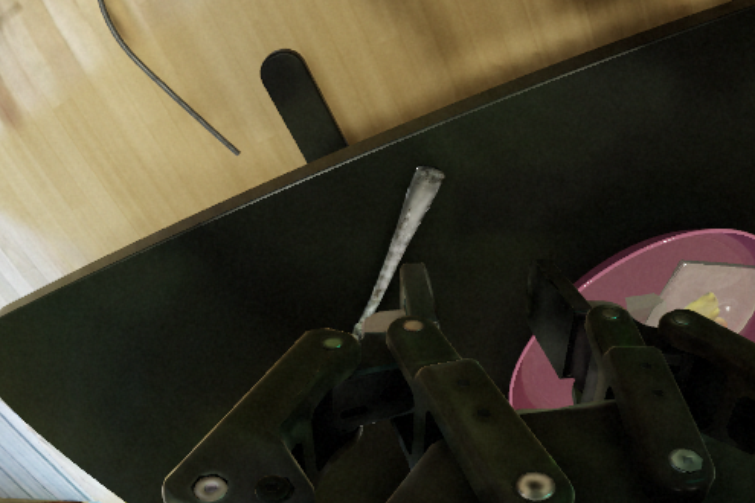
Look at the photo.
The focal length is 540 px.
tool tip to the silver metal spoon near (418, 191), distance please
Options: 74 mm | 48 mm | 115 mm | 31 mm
74 mm
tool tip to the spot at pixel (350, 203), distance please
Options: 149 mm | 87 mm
87 mm
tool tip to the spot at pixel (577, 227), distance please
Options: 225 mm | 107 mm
107 mm
